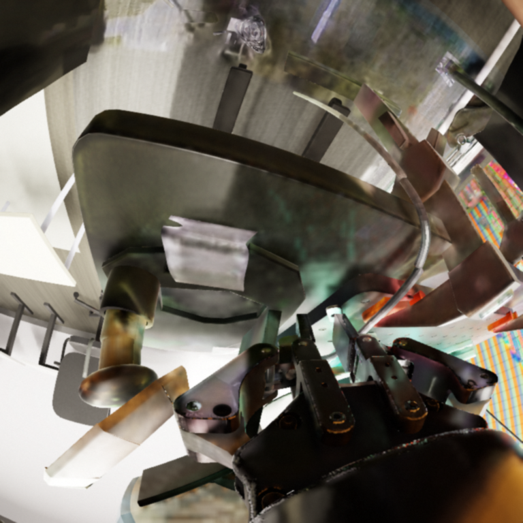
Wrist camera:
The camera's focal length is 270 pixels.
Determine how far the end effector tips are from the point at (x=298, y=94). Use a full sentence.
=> The point at (x=298, y=94) sits 29.9 centimetres from the gripper's fingertips.
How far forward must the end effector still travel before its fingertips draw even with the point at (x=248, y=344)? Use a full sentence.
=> The approach depth from the fingertips to the point at (x=248, y=344) is about 2.4 centimetres.
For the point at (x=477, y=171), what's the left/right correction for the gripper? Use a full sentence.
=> Measured left/right from the fingertips, the point at (x=477, y=171) sits 28.4 centimetres to the right.
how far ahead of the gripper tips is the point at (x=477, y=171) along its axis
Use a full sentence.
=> The axial distance from the jaws to the point at (x=477, y=171) is 16.4 centimetres.
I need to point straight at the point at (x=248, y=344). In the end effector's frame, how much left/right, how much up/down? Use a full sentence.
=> Aligning the claw with the point at (x=248, y=344) in gripper coordinates takes 4.9 centimetres to the left and 2.5 centimetres down.
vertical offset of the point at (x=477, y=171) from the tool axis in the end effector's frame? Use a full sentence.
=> To bring the jaws onto the point at (x=477, y=171) vertically in the wrist view, the gripper should travel 15.3 centimetres up.
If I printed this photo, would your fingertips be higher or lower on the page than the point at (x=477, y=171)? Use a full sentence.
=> The fingertips are lower in the photo.
